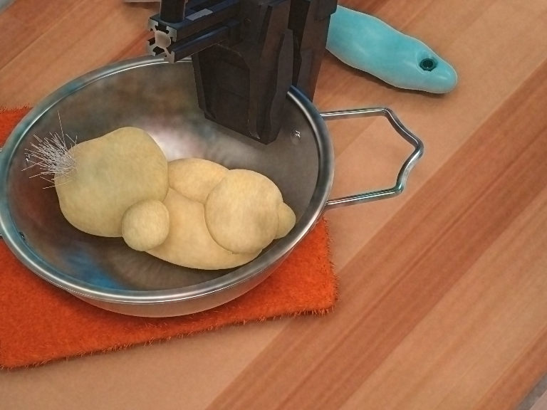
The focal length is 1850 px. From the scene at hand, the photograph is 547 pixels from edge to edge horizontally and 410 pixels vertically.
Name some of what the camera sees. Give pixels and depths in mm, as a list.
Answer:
- spatula (375, 50): 573 mm

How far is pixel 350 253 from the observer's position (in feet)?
1.76

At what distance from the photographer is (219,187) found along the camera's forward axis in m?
0.52

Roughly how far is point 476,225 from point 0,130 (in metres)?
0.15

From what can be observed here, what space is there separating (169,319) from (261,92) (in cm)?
6.9

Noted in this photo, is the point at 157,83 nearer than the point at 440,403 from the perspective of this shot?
No

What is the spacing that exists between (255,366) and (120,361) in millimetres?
39

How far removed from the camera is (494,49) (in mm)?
584

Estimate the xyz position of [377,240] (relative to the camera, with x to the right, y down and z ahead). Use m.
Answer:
(0.030, 0.010, 0.539)

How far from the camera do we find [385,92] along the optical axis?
1.897ft

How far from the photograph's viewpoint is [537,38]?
58.5cm

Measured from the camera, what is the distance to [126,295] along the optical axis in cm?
48.9

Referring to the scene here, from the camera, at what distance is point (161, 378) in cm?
51.7

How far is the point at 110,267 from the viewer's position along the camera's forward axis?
53.5 centimetres

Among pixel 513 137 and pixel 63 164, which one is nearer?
pixel 63 164

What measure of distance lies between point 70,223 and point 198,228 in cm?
4.5

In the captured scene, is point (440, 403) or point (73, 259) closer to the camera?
point (440, 403)

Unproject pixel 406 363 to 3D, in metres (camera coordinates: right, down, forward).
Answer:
(0.036, 0.044, 0.509)
